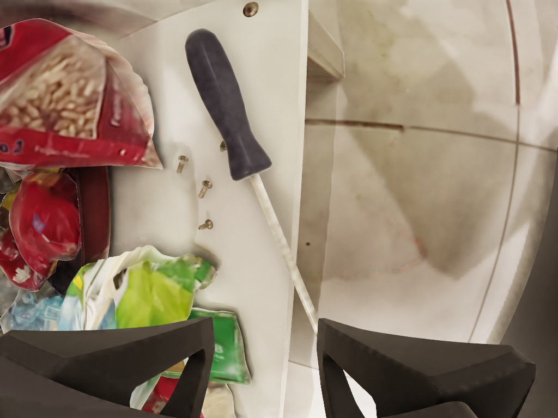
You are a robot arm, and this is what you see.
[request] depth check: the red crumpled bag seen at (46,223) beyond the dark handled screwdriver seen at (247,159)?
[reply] Yep
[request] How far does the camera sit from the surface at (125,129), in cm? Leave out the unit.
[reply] 17.1
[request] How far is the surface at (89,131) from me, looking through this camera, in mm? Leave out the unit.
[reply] 155
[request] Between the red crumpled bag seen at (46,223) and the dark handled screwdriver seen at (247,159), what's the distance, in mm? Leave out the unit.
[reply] 248
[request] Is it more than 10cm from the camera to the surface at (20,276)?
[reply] Yep
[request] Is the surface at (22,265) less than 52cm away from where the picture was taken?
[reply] Yep
